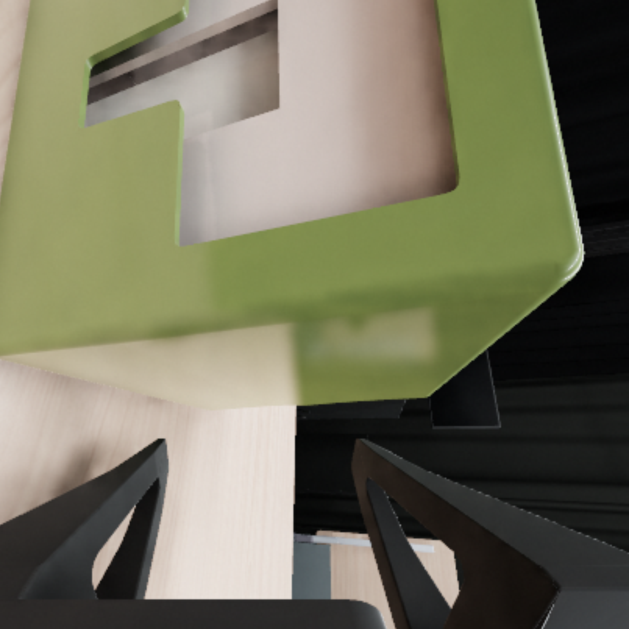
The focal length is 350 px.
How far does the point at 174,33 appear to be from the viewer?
105 mm

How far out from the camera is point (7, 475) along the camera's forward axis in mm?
72

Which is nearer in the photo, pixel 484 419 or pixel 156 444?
pixel 156 444

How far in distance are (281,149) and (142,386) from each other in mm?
90

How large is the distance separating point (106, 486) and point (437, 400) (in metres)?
2.02

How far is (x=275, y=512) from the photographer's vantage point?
13.23 inches

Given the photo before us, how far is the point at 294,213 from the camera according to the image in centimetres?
7.9

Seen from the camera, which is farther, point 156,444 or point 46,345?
point 156,444

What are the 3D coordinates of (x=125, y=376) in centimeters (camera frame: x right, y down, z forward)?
(-6.3, 2.1, 10.1)

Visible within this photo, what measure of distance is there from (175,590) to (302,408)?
177.0 cm

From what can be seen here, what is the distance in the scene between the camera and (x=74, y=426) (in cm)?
9.8

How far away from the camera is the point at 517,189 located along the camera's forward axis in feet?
0.22

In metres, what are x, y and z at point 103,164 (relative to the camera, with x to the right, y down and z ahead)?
(-0.054, -0.036, 0.084)

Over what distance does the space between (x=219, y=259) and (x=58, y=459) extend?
0.284ft

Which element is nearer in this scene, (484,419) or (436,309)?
(436,309)

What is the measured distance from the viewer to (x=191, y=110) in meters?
0.10

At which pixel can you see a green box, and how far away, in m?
(258, 150), 0.086 m

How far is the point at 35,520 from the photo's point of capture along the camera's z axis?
49mm
